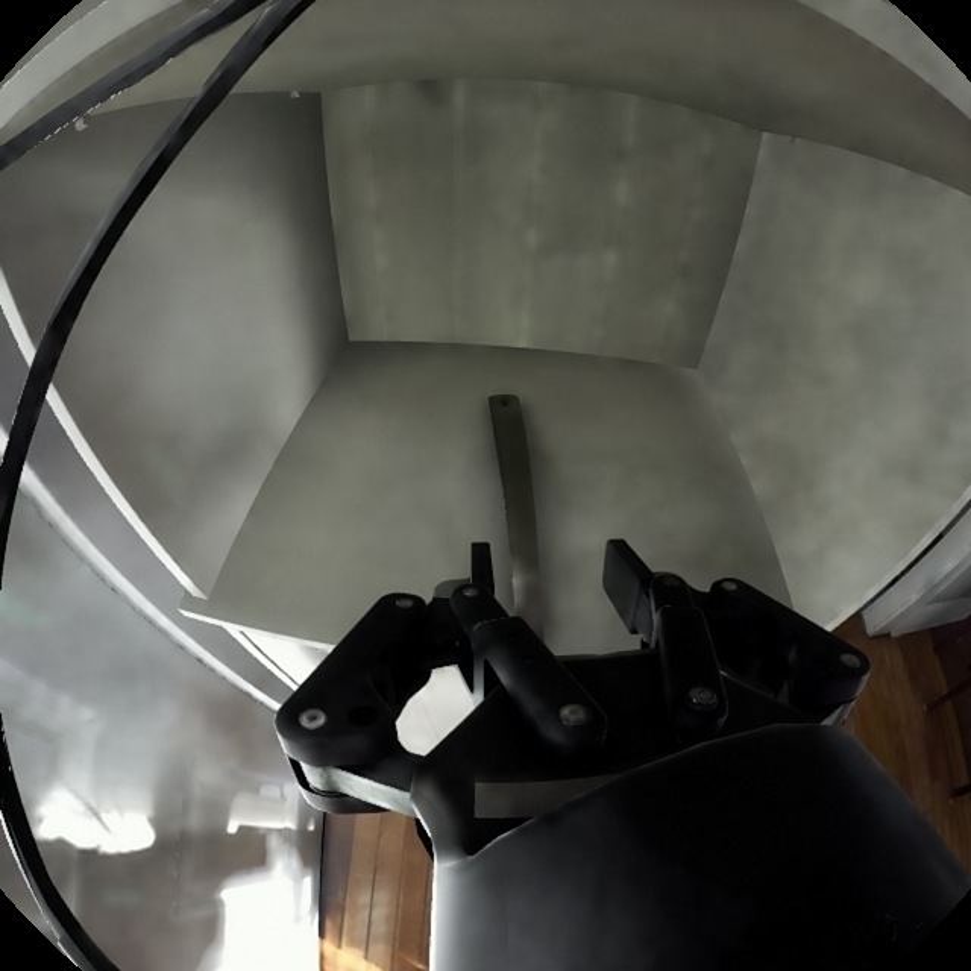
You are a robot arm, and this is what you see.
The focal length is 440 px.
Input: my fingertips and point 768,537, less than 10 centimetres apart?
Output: no
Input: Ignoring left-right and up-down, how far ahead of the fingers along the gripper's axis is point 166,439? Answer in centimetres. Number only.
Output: 1.8
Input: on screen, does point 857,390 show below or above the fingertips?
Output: above
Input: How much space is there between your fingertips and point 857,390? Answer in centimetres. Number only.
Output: 19.1
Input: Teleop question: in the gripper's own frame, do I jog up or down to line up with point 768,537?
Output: down
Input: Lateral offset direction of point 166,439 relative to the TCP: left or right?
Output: left
